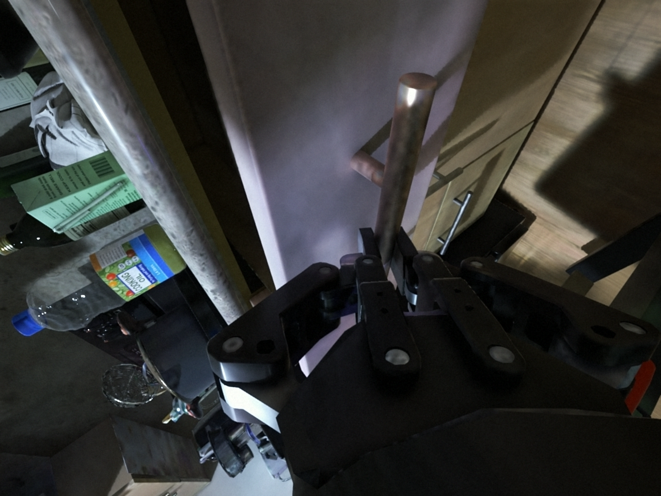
[request] Can you see whether the green box at pixel (65, 194) or the clear oil bottle at pixel (77, 297) is farther from the camera?
[reply] The clear oil bottle
[request] I'd like to know which is nearer the camera: the surface at (551, 125) or the surface at (513, 108).
[reply] The surface at (513, 108)
[request] depth check: the surface at (606, 0) beyond the surface at (545, 187)?
[reply] No
[request] What distance is the surface at (640, 73) from the camera at?
[reply] 23.3 in
[request] I need to know: is the surface at (142, 234) over 10 in from the camera?
[reply] Yes
[request] What's the depth to the surface at (657, 78)?
[reply] 22.8 in
